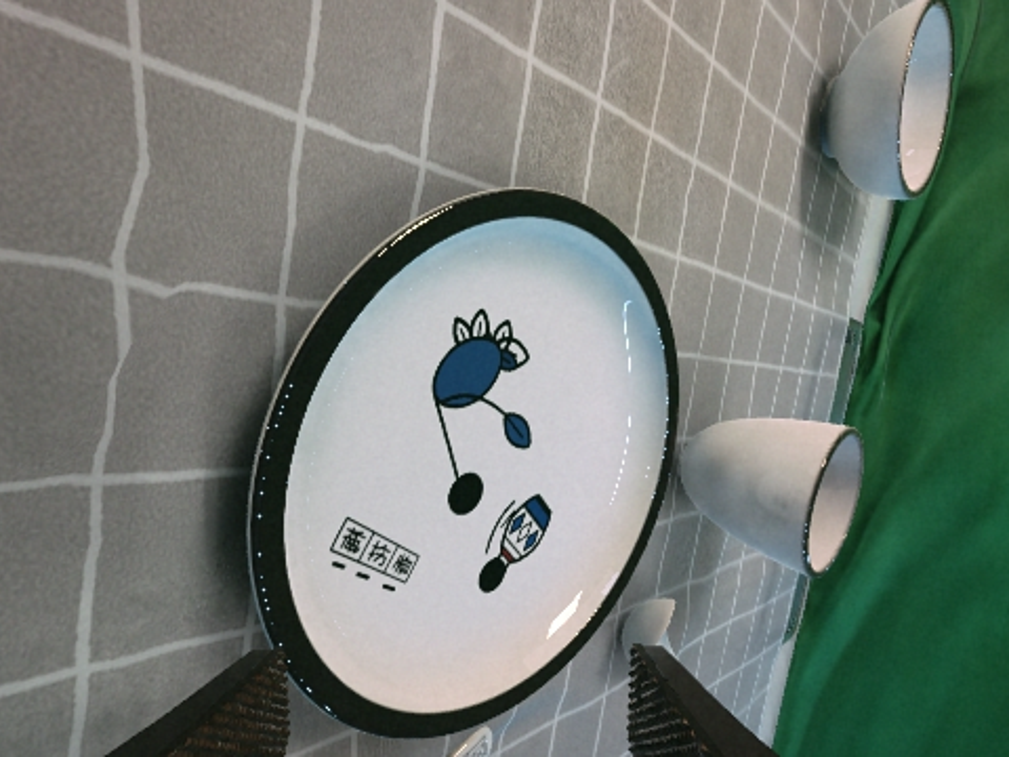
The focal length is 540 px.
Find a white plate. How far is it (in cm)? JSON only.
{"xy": [507, 457], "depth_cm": 20.4}
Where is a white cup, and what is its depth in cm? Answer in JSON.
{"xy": [740, 476], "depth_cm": 26.4}
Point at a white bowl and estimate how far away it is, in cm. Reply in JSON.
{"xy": [881, 112], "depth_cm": 30.4}
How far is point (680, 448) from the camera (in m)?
0.306
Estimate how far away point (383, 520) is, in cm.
17.2
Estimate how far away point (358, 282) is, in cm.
13.4
